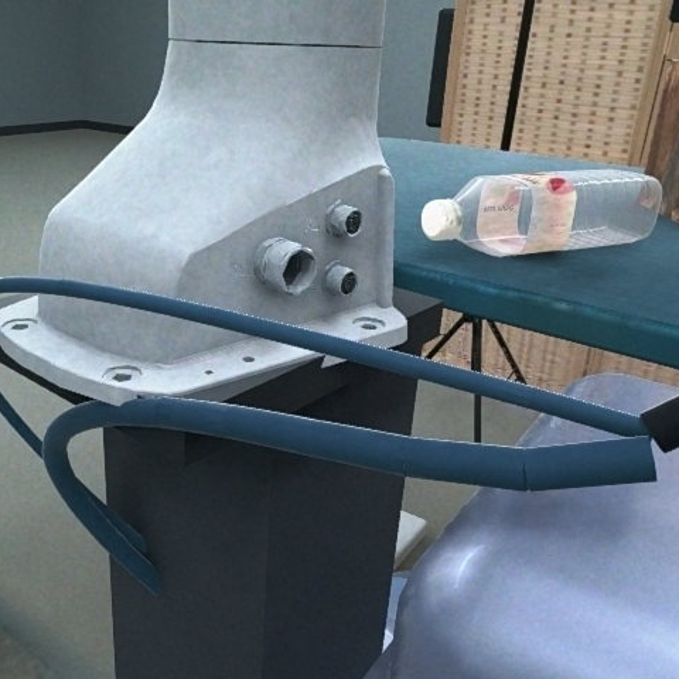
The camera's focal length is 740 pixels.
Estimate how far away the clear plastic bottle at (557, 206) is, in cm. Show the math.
Real size ≈ 6.6 cm
Edge pixels: (556, 171), (560, 250)
Apparent size = √((560 - 556)² + (250 - 171)²) = 79 px
Depth = focal length · real size / apparent size = 740 · 6.6 / 79 = 61.8 cm
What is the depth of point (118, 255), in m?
0.32
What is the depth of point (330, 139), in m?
0.35
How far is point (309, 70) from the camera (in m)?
0.34
